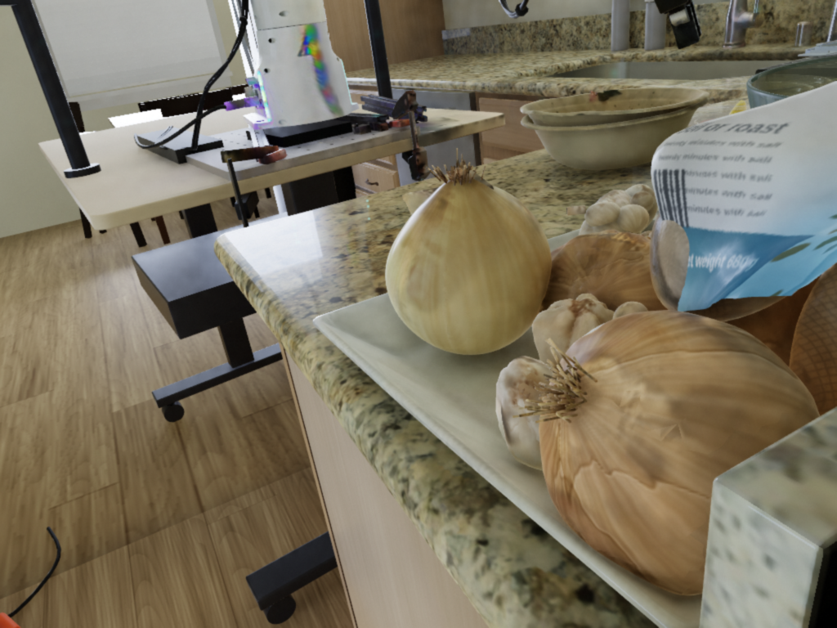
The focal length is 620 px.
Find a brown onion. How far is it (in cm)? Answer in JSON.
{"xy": [620, 460], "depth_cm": 17.7}
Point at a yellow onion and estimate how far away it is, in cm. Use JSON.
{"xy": [441, 267], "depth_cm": 30.9}
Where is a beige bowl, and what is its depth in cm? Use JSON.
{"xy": [633, 134], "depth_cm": 64.4}
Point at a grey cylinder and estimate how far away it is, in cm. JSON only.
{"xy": [617, 8], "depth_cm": 191.4}
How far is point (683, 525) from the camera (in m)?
0.167
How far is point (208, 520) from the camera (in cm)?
160.2
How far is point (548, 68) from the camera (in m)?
1.842
